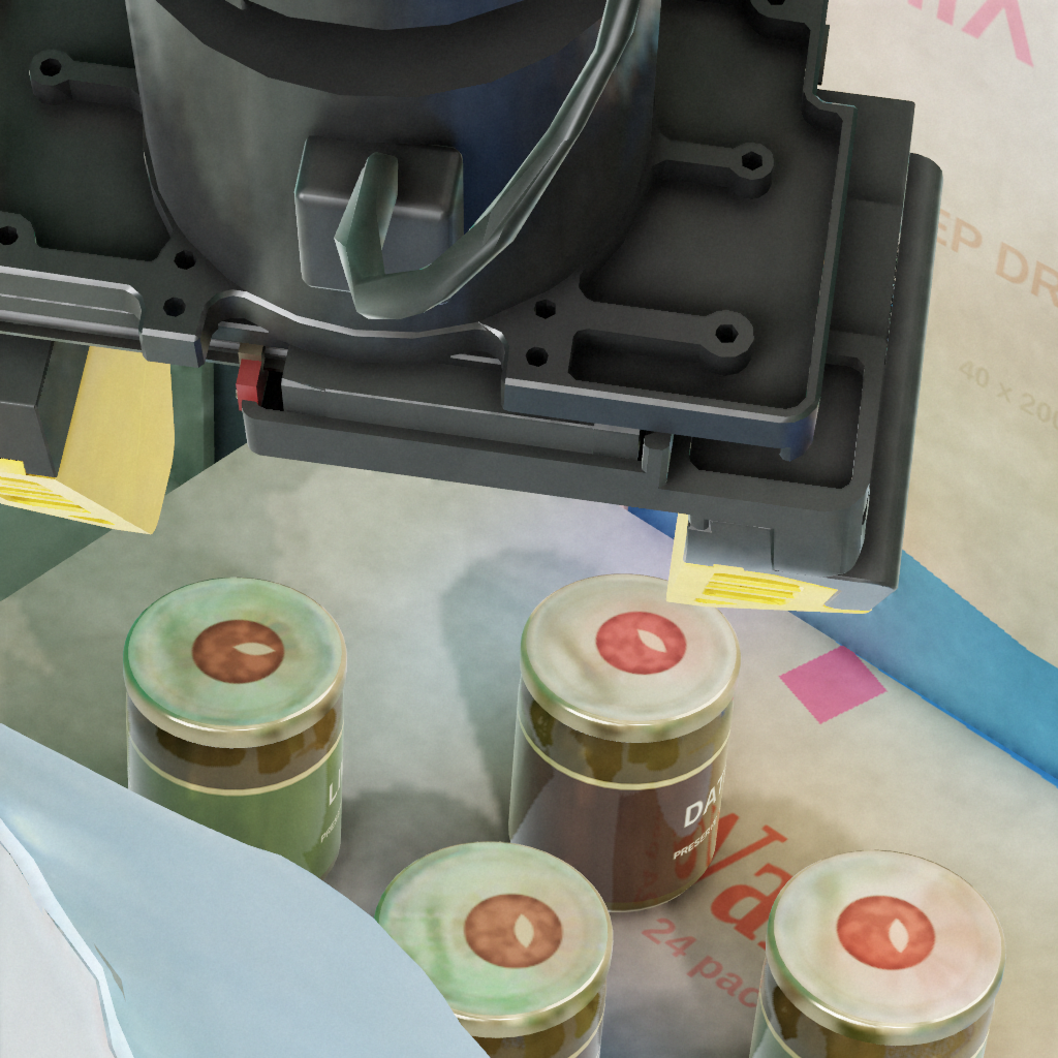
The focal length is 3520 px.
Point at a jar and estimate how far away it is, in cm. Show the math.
Pixel: (612, 750)
Edge pixels: (515, 732), (727, 753)
Apparent span = √((727 − 515)² + (753 − 732)²) = 213 px
Physical span ≈ 4.7 cm
Depth = focal length × physical span / apparent span = 3520 × 4.7 / 213 = 77.7 cm
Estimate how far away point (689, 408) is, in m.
0.380
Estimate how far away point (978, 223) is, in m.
0.769
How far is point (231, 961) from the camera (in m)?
0.526
